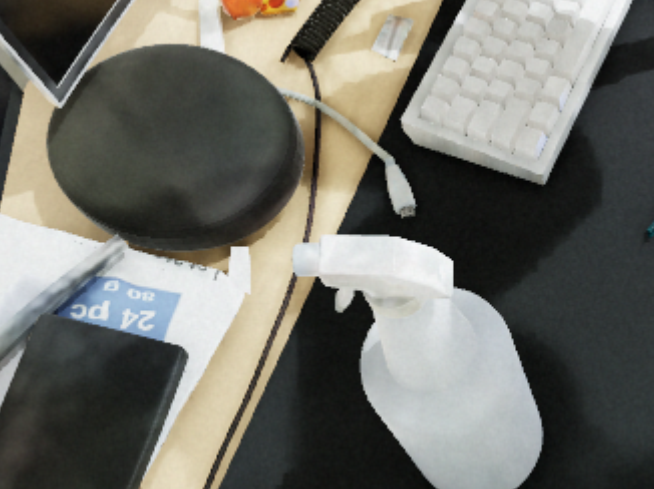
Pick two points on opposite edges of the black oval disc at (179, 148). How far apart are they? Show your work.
Real size ≈ 20.5 cm
Edge pixels: (46, 148), (304, 148)
Apparent size = 304 − 46 = 258 px
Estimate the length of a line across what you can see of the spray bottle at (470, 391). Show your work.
Real size ≈ 8.2 cm
Edge pixels: (385, 422), (523, 373)
Apparent size = √((523 − 385)² + (422 − 373)²) = 146 px
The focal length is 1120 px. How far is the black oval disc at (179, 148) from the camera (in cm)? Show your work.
Depth = focal length × real size / apparent size = 1120 × 20.5 / 258 = 89.0 cm
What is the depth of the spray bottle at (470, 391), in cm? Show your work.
Depth = focal length × real size / apparent size = 1120 × 8.2 / 146 = 62.9 cm
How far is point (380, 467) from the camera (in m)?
0.748
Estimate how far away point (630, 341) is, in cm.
75.6
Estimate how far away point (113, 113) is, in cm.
87.1
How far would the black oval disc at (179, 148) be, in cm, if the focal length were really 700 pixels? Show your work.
Depth = focal length × real size / apparent size = 700 × 20.5 / 258 = 55.6 cm
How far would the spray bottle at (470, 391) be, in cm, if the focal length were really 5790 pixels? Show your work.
Depth = focal length × real size / apparent size = 5790 × 8.2 / 146 = 325.2 cm
